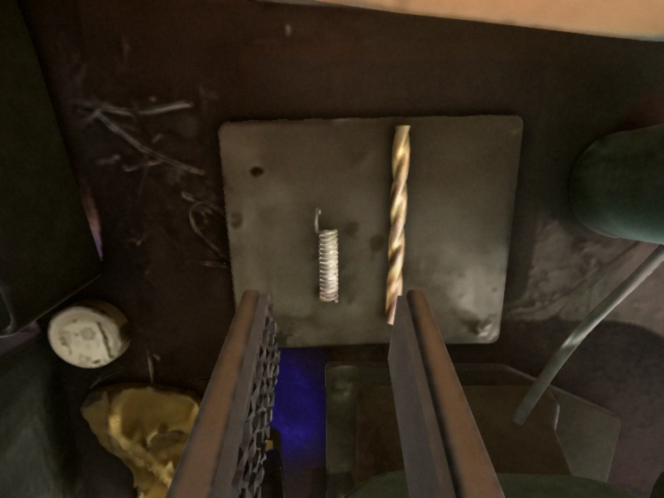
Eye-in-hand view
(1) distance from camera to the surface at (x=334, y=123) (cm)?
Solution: about 20 centimetres
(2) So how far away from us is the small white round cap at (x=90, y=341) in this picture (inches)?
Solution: about 9 inches
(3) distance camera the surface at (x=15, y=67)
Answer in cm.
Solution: about 18 centimetres
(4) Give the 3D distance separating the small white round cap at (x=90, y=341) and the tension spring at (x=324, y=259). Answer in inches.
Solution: about 7 inches
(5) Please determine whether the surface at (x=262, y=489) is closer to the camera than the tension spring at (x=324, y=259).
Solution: yes
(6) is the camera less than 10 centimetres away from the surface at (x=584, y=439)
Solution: no
